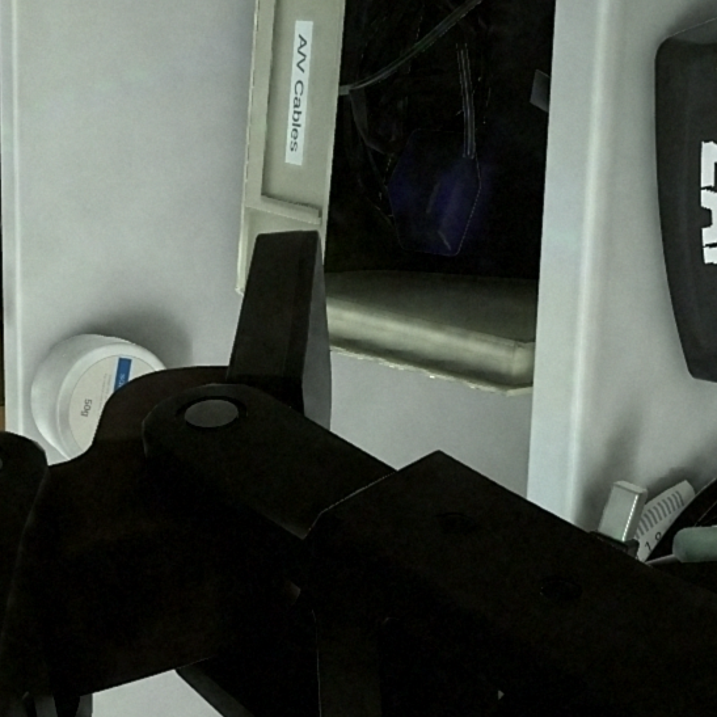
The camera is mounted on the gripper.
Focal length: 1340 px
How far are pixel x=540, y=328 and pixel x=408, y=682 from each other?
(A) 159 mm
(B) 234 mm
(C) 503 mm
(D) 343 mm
B
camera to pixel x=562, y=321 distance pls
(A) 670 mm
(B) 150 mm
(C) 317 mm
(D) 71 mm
C
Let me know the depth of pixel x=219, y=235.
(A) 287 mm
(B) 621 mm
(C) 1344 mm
B
